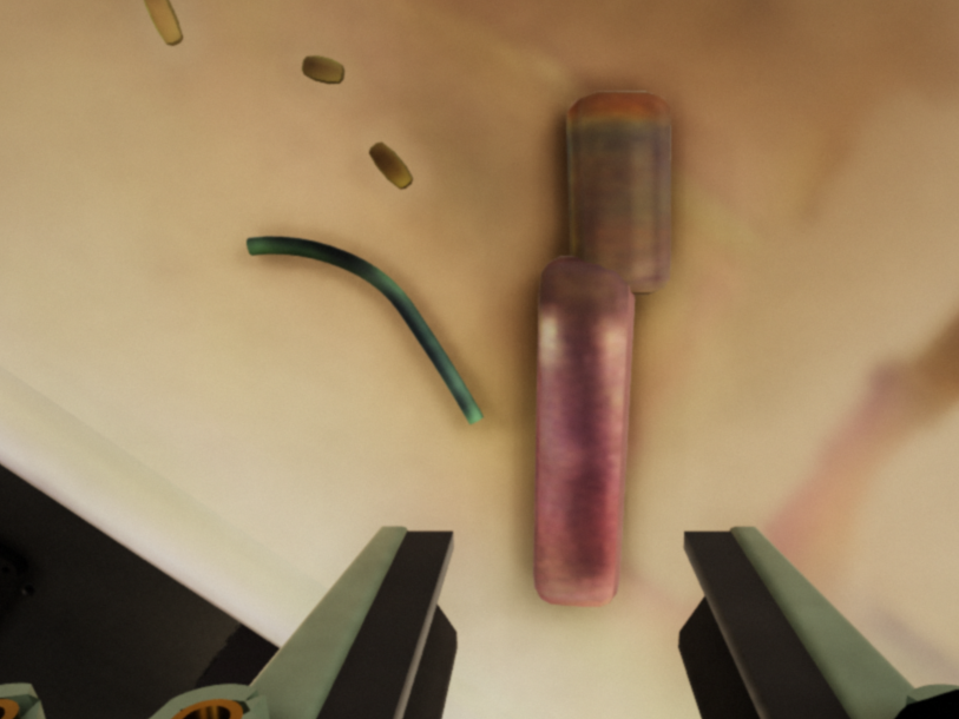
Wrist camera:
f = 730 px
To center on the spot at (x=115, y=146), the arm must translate left.
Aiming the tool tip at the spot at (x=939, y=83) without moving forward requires 3in to the right and 3in up.
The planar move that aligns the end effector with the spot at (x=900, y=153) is 3in to the right and 3in up.
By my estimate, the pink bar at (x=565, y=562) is 6in from the camera.
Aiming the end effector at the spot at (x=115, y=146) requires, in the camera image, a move up.
